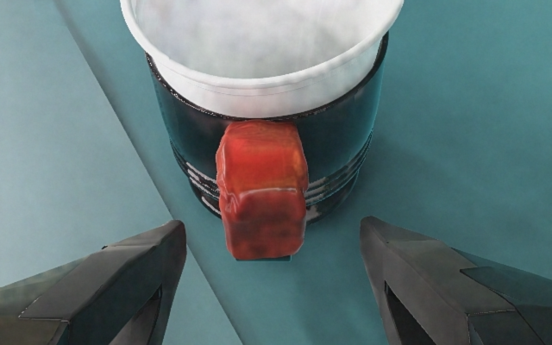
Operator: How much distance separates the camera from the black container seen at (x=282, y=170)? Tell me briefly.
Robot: About 6.1 in from the camera.
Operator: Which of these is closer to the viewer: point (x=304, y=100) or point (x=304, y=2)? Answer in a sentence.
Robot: Point (x=304, y=100) is nearer.
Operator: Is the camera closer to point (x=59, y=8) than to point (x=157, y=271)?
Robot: No.
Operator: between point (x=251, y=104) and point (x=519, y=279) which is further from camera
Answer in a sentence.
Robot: Point (x=251, y=104) is more distant.
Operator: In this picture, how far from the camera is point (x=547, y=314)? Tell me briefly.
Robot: 3.6 in from the camera.
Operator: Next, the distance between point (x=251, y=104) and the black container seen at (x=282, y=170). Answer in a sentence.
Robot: It's about 0.8 in.
